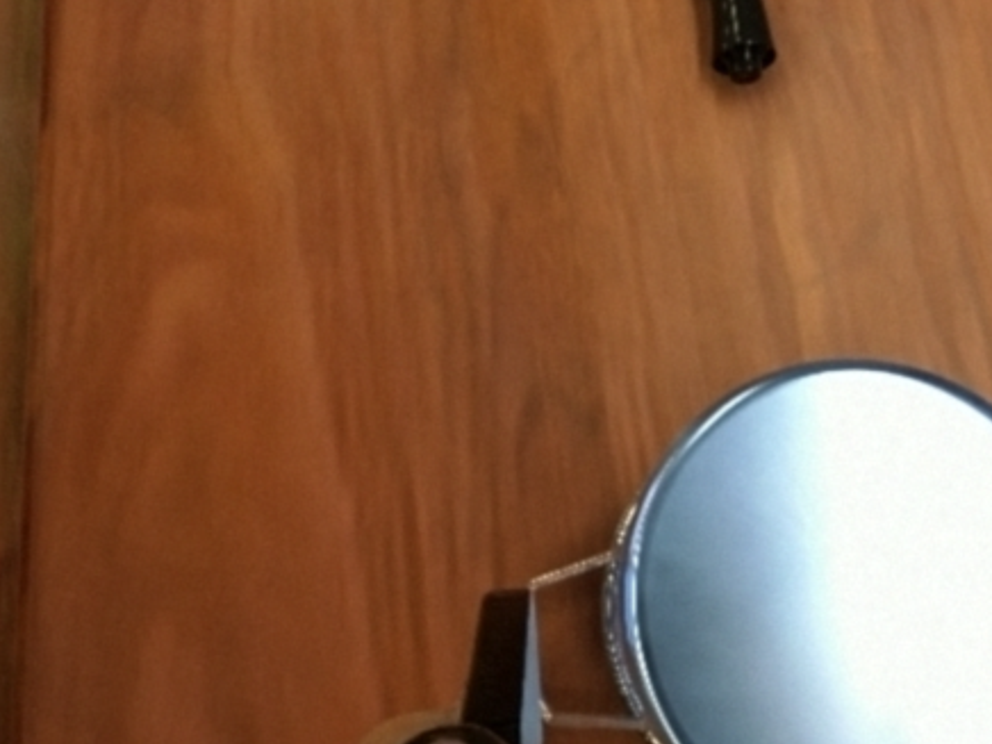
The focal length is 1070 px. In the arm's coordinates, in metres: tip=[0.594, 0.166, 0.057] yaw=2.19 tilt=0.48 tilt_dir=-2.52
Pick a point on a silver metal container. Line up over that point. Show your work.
Silver metal container: pixel (822, 620)
Where the gripper would land: (745, 606)
Gap right in the picture ≈ 0.013 m
Gap up in the picture ≈ -0.003 m
Picture right, in the arm's axes = (cos(yaw), sin(yaw)) = (cos(2.19), sin(2.19)) = (-0.580, 0.814)
Picture up, in the arm's axes = (-sin(yaw), cos(yaw)) = (-0.814, -0.580)
Move = gap right × picture right + gap up × picture up = 0.013 × (-0.580, 0.814) + (-0.003) × (-0.814, -0.580) = (-0.005, 0.012) m
New position = tip + move = (0.594, 0.166) + (-0.005, 0.012) = (0.589, 0.178) m
Distance to move = √((-0.005)² + 0.012²) = 0.013 m
Lined up before the move (within 0.02 m)? 0.013 < 0.02, so yes
